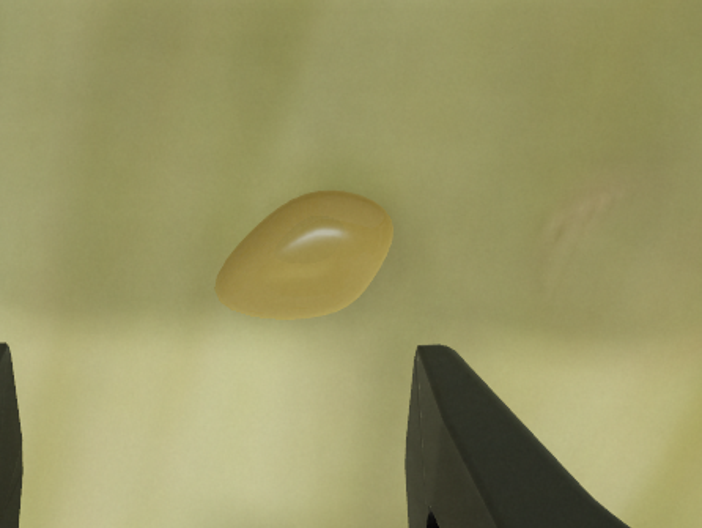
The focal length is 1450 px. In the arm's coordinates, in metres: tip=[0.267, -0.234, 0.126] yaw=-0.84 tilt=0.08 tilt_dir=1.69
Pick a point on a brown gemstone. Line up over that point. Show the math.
Brown gemstone: at (323, 273)
Where the gripper would land: (242, 170)
Offset right in the image ~ 0.010 m
Offset up in the image ~ -0.009 m
Image right, in the arm's axes = (cos(yaw), sin(yaw)) = (cos(-0.84), sin(-0.84)) = (0.667, -0.745)
Image up, in the arm's axes = (-sin(yaw), cos(yaw)) = (0.745, 0.667)
Move = offset right * image right + offset up * image up = 0.010 * (0.667, -0.745) + (-0.009) * (0.745, 0.667) = (0.000, -0.013) m
New position = tip + move = (0.267, -0.234) + (0.000, -0.013) = (0.267, -0.247) m
Distance to move = sqrt(0.000**2 + (-0.013)**2) = 0.013 m
Lined up before the move (within 0.02 m)? 0.013 < 0.02, so yes
